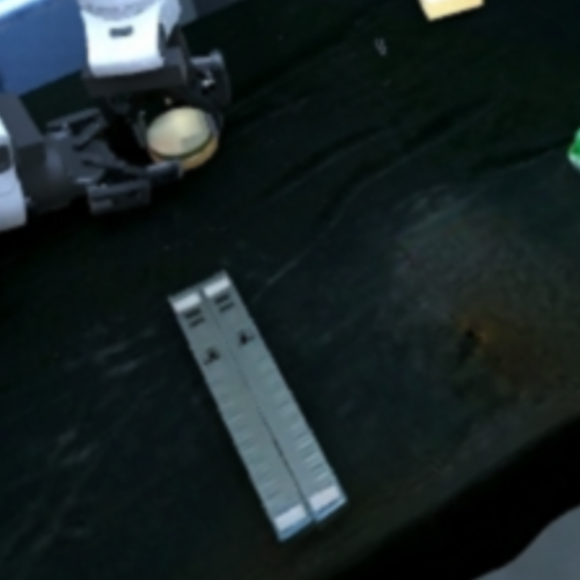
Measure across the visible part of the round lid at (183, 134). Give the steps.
Actual span ≈ 7.3 cm
Opposite edges: (147, 134), (212, 134)
Span in pixels = 212 − 147 = 65 px
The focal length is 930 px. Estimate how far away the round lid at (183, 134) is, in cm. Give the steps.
Distance from the camera = focal length × actual span / span in pixels = 930 × 7.3 / 65 = 104.4 cm
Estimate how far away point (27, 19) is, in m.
1.270
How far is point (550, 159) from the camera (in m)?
0.992
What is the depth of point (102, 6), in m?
0.843
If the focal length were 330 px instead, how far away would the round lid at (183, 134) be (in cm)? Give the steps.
Distance from the camera = focal length × actual span / span in pixels = 330 × 7.3 / 65 = 37.1 cm
